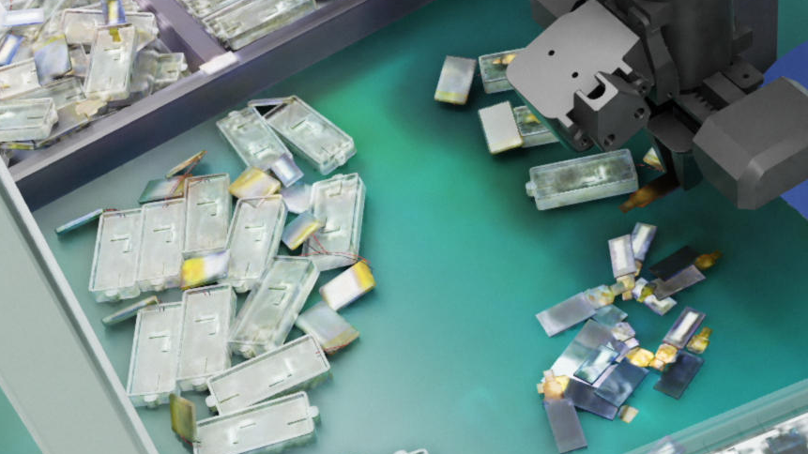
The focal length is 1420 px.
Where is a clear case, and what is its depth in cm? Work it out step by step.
Location: (266, 329)
Opposite edges: (244, 357), (301, 255)
Size in the image = √((301 − 244)² + (357 − 255)²) = 117 px
Physical size ≈ 6.5 cm
Depth = focal length × physical size / size in the image = 1420 × 6.5 / 117 = 78.9 cm
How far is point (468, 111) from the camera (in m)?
0.862
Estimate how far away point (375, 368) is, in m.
0.734
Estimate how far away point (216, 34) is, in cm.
90.5
